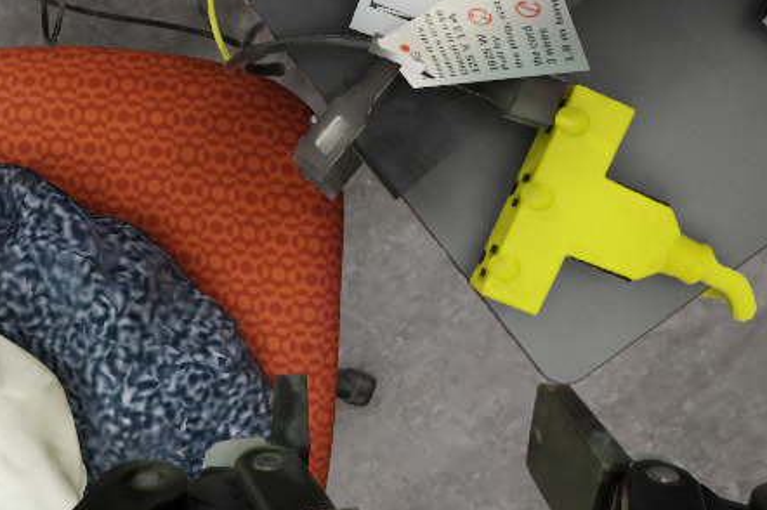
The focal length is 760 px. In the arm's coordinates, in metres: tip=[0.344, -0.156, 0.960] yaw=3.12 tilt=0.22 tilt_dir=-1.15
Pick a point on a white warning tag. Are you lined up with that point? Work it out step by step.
White warning tag: pixel (431, 47)
Going straight down, the gripper lands at: (366, 244)
Offset right in the image ≈ 0.014 m
Offset up in the image ≈ 0.121 m
Image right, in the arm's axes = (cos(yaw), sin(yaw)) = (cos(3.12), sin(3.12)) = (-1.000, 0.022)
Image up, in the arm's axes = (-sin(yaw), cos(yaw)) = (-0.022, -1.000)
Move = offset right × image right + offset up × image up = 0.014 × (-1.000, 0.022) + 0.121 × (-0.022, -1.000) = (-0.017, -0.121) m
Target = tip + move = (0.344, -0.156) + (-0.017, -0.121) = (0.327, -0.277) m
Length of the move = √((-0.017)² + (-0.121)²) = 0.122 m
Lined up (within 0.02 m)? 0.122 ≥ 0.02, so no
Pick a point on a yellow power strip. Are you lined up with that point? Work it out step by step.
Yellow power strip: pixel (566, 162)
Going straight down, the gripper lands at: (366, 244)
Offset right in the image ≈ 0.082 m
Offset up in the image ≈ 0.074 m
Image right, in the arm's axes = (cos(yaw), sin(yaw)) = (cos(3.12), sin(3.12)) = (-1.000, 0.022)
Image up, in the arm's axes = (-sin(yaw), cos(yaw)) = (-0.022, -1.000)
Move = offset right × image right + offset up × image up = 0.082 × (-1.000, 0.022) + 0.074 × (-0.022, -1.000) = (-0.084, -0.072) m
Target = tip + move = (0.344, -0.156) + (-0.084, -0.072) = (0.260, -0.228) m
Length of the move = √((-0.084)² + (-0.072)²) = 0.111 m
Lined up (within 0.02 m)? 0.111 ≥ 0.02, so no
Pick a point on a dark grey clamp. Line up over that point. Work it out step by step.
Dark grey clamp: pixel (342, 118)
Going straight down, the gripper lands at: (366, 244)
Offset right in the image ≈ -0.025 m
Offset up in the image ≈ 0.089 m
Image right, in the arm's axes = (cos(yaw), sin(yaw)) = (cos(3.12), sin(3.12)) = (-1.000, 0.022)
Image up, in the arm's axes = (-sin(yaw), cos(yaw)) = (-0.022, -1.000)
Move = offset right × image right + offset up × image up = -0.025 × (-1.000, 0.022) + 0.089 × (-0.022, -1.000) = (0.023, -0.090) m
Target = tip + move = (0.344, -0.156) + (0.023, -0.090) = (0.367, -0.246) m
Length of the move = √(0.023² + (-0.090)²) = 0.093 m
Lined up before moving (within 0.02 m)? 0.093 ≥ 0.02, so no
